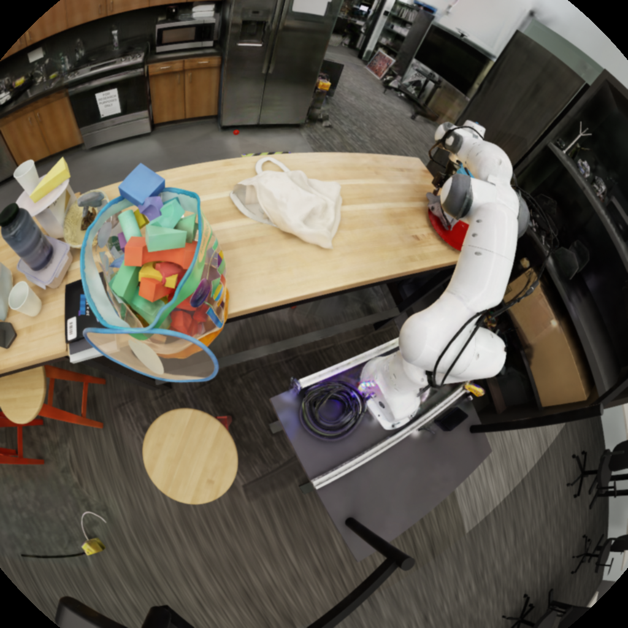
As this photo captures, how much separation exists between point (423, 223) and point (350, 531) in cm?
107.4

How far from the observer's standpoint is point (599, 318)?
926 mm

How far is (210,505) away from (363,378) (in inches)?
49.57

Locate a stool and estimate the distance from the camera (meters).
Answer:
(209,465), 0.789 meters

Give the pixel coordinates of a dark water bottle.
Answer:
(36, 259)

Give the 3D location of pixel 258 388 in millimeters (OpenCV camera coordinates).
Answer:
(-329, 441, 1587)

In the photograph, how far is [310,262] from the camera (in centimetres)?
78.9

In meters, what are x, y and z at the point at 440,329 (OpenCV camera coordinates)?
(0.215, 0.026, 0.441)

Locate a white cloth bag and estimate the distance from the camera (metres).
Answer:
(265, 191), 0.720 metres

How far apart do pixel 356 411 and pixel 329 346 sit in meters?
1.091

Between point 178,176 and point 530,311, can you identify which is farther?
point 530,311

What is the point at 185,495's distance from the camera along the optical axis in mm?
724

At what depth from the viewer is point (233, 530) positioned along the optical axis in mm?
1219

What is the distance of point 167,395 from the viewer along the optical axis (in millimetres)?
1422

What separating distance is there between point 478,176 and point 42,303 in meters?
1.203

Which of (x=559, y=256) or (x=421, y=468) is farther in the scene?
(x=559, y=256)

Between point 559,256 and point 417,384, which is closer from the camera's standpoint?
point 417,384

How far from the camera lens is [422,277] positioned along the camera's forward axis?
211.1 cm

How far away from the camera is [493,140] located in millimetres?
967

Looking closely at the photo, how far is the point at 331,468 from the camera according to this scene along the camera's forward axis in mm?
660

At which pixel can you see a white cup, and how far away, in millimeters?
(33, 180), 442 millimeters
